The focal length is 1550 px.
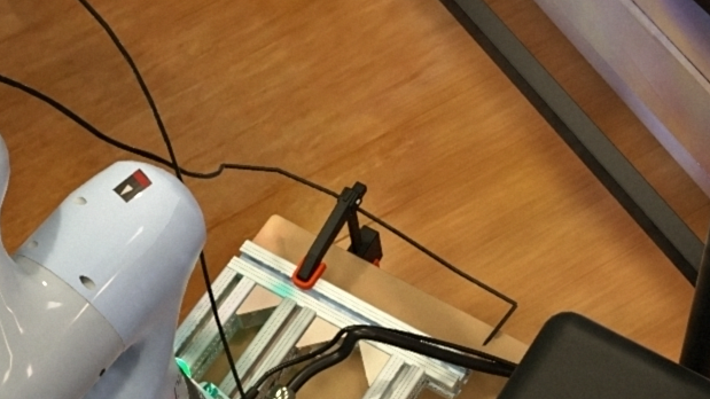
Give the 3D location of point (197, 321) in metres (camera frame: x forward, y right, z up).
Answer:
(1.563, -0.157, -0.123)

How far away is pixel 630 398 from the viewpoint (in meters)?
1.29

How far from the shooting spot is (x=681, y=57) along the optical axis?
7.773ft

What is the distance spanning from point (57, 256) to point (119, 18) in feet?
5.65

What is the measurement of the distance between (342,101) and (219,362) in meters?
1.16

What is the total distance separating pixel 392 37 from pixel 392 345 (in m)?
1.36

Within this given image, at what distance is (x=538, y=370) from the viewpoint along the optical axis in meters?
1.31

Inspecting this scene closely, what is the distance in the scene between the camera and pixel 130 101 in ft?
8.92

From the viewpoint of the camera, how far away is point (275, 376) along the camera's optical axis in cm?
153.5

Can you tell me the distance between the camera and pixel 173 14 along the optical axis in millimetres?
2811

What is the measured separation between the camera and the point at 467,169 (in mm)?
2590

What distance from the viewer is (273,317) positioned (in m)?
1.56

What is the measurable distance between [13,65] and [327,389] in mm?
1422

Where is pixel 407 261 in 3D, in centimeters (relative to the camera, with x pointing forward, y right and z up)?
(250.7, 8.5, -10.1)

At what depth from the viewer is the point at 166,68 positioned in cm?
275.0

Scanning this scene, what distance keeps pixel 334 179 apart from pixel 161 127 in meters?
1.31

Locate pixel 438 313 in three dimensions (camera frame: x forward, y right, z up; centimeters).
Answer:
(158.0, 8.6, -11.7)
